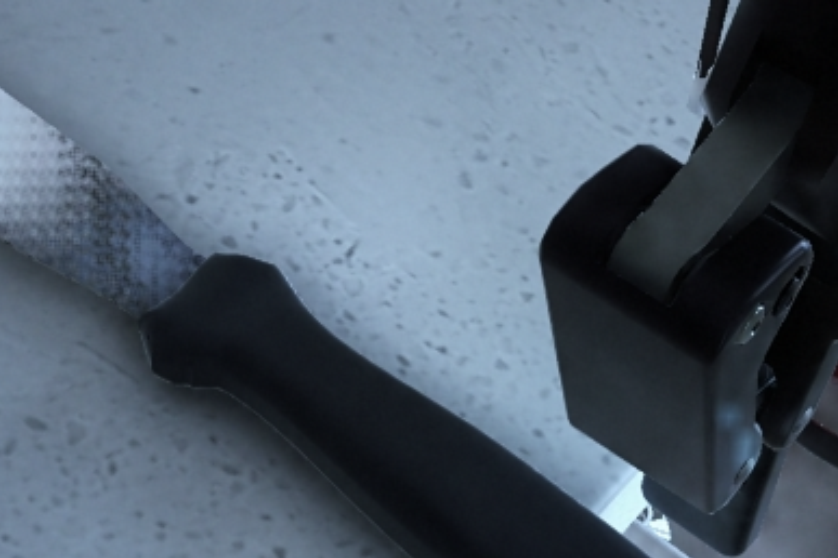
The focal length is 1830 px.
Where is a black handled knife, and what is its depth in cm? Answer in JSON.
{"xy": [345, 424], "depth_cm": 36.9}
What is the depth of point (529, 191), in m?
0.435
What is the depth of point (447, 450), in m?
0.370
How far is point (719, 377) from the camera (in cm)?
22.4
